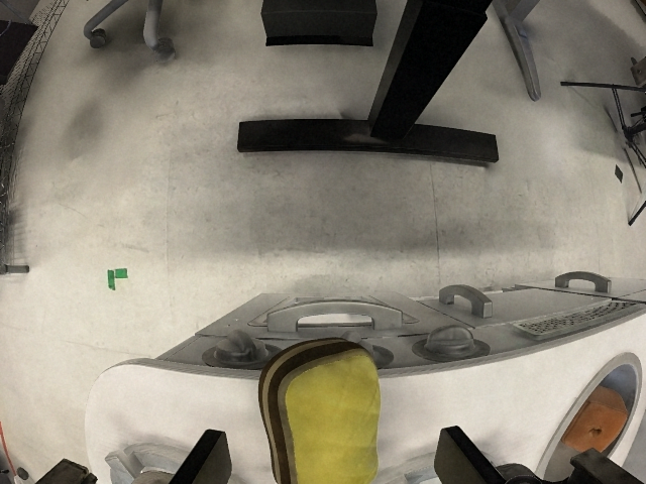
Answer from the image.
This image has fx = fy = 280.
How far is pixel [509, 300] from me, looking through this camera, in inches? Digits only.
13.0
For the grey panel at [610, 284] and the office chair at [159, 49], whose distance to the camera is larger?
office chair
Is the yellow striped plush toy at [316, 437] further away from the camera than the knob at [452, 345]?
no
Calculate the distance from the knob at [452, 345] to pixel [608, 385]. (Unit: inches) Digits only.
9.3
